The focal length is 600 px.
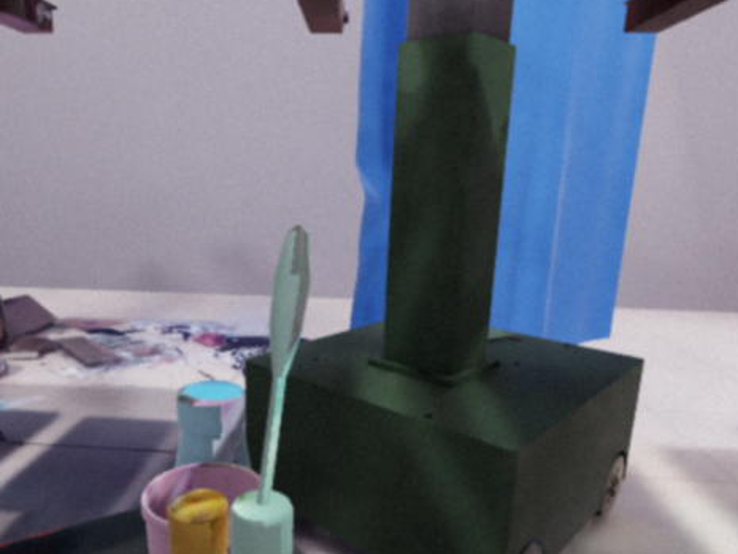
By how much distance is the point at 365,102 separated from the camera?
1539 mm

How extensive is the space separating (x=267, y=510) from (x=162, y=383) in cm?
169.8

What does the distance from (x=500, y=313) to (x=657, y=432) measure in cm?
59.2

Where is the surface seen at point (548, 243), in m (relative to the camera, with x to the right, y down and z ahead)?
(0.584, -0.099, 2.048)

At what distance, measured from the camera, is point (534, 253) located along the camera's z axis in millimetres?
2048

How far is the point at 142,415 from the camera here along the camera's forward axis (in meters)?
1.566

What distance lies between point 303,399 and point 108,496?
1.695ft

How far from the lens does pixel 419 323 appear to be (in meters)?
1.029

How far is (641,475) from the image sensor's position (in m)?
1.391

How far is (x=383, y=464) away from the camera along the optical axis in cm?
90.2

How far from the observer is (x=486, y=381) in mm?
1029

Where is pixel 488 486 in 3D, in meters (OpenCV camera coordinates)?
(0.158, 0.283, 0.792)

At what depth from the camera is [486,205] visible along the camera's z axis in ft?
3.351

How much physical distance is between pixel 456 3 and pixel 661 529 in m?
1.023

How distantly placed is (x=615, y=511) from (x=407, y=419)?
0.634 m

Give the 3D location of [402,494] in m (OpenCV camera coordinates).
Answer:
(0.049, 0.332, 0.885)

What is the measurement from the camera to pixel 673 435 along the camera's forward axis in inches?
64.05

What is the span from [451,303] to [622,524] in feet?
1.981
